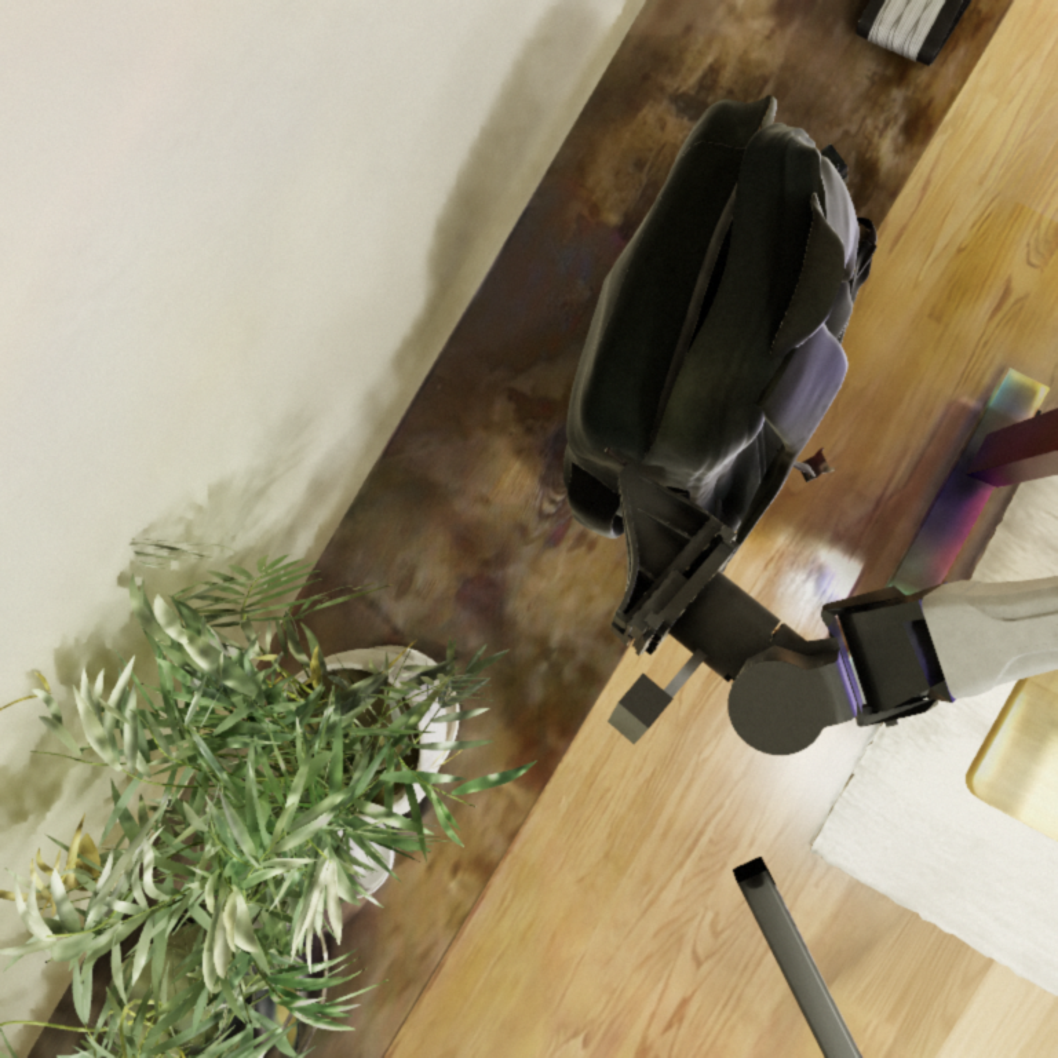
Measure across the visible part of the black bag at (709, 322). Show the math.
Physical size ≈ 18.7 cm
Edge pixels: (602, 290), (847, 364)
Size in pixels = √((847 − 602)² + (364 − 290)²) = 256 px
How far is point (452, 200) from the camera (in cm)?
90.9
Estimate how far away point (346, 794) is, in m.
0.602
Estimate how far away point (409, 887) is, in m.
1.041
